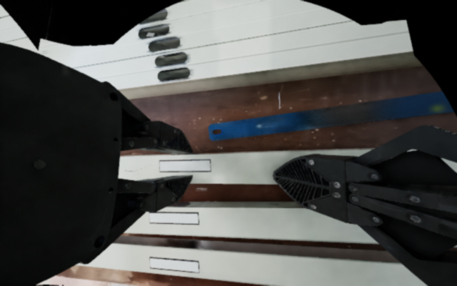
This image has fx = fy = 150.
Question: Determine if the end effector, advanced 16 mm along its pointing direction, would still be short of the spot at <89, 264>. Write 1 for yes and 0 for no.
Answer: 1

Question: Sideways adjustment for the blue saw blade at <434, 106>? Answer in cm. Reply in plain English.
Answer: The TCP must translate sideways to align with the blue saw blade at <434, 106>, by 29.6 cm to the right.

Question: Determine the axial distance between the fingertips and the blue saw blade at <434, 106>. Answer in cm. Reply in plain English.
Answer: The remaining forward travel before the fingers are even with the blue saw blade at <434, 106> is 1.5 cm.

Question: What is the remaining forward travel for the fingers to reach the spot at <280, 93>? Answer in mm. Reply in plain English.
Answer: The forward offset of the spot at <280, 93> from the gripper's fingertips along the gripper's pointing direction is 11 mm.

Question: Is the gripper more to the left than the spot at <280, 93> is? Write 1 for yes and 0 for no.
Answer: 1

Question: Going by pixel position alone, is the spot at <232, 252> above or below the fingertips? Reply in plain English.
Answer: In the image, the spot at <232, 252> is below the fingertips.

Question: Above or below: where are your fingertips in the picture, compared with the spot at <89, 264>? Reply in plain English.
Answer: In the picture, the fingertips are above the spot at <89, 264>.

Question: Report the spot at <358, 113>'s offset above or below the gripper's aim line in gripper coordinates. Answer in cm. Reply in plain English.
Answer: The up/down offset of the spot at <358, 113> from the tool axis, in the gripper's own frame, is 6.2 cm up.

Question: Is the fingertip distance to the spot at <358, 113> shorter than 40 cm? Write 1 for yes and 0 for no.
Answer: 1

